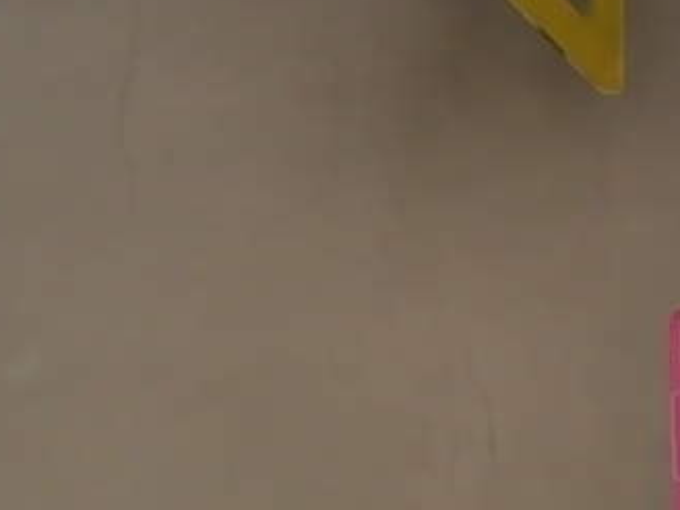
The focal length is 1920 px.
- Is point (457, 133) less than 16 in away from where the picture was taken?
- Yes.
- When you look at this picture and think about how far things are from the camera, which would you say is nearer, point (364, 98) or point (544, 15)?
- Point (544, 15).
- Depth to point (373, 176), please. (Unit: inches)
- Around 9 in.
